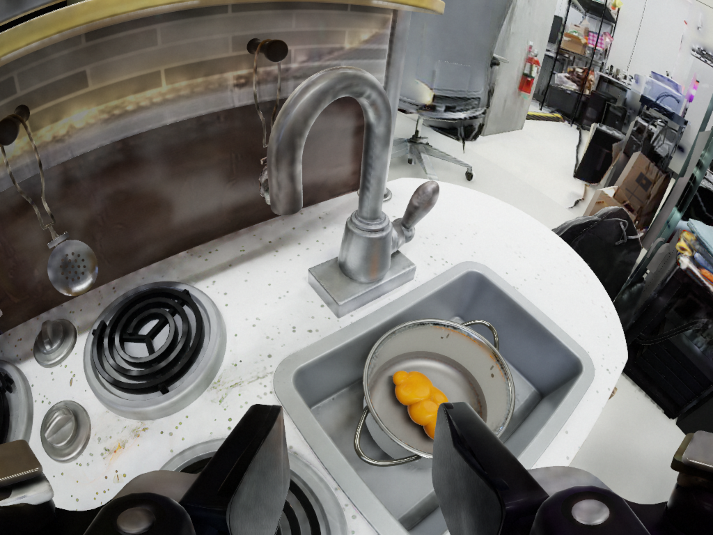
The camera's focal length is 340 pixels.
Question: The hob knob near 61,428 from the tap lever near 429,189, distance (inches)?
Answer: about 13.8 in

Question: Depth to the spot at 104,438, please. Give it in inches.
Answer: about 7.0 in

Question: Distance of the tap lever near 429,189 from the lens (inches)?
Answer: about 10.3 in

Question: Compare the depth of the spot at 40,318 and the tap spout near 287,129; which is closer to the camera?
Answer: the tap spout near 287,129

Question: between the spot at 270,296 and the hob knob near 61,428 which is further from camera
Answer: the spot at 270,296

